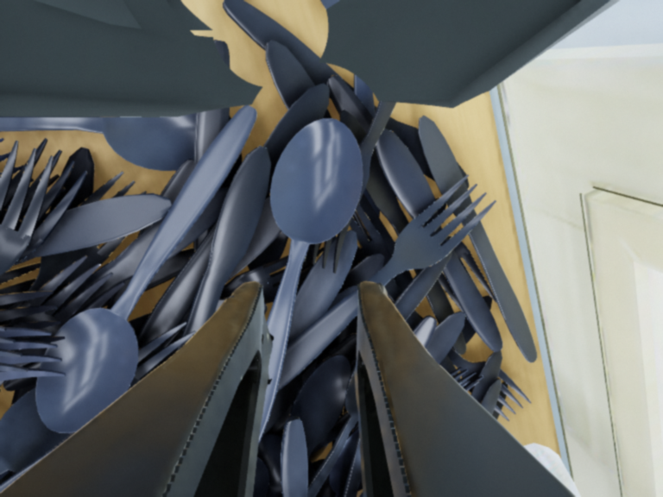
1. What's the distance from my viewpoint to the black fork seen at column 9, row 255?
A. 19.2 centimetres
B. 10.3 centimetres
A
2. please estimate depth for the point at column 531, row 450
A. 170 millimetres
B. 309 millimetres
B
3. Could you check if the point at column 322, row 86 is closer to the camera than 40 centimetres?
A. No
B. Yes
B
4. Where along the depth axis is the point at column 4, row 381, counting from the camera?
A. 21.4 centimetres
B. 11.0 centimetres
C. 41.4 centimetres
A
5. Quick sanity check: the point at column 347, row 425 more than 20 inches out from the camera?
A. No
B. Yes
A
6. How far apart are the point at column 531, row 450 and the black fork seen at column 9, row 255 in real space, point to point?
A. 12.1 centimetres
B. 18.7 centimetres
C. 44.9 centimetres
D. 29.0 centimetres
D
